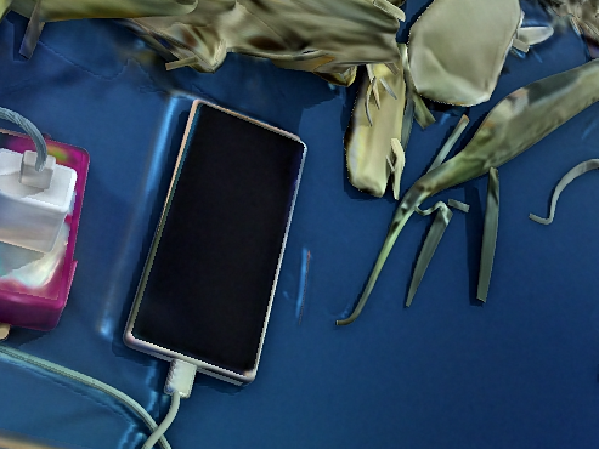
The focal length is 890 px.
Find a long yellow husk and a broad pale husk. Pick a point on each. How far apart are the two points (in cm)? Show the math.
Long yellow husk: at (366, 145), depth ≈ 59.1 cm
Broad pale husk: at (485, 10), depth ≈ 66.1 cm
Offset in the image plane ≈ 14.7 cm
Depth offset = 66.1 - 59.1 = 7.0 cm
Distance = sqrt(offset in the image plane^2 + depth offset^2) = sqrt(14.7^2 + 7.0^2) = 16.3 cm
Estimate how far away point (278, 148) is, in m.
0.570
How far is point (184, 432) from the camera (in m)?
0.488
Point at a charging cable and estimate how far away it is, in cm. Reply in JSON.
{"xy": [177, 371], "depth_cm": 49.1}
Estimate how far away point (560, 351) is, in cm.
58.8
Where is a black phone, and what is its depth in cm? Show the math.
Position in the image: (177, 313)
Opposite edges: (158, 224), (281, 261)
Span in pixels = sqrt((281 - 158)^2 + (261 - 224)^2) = 128 px
Actual span ≈ 7.8 cm
Distance = focal length * actual span / span in pixels = 890 * 7.8 / 128 = 54.2 cm
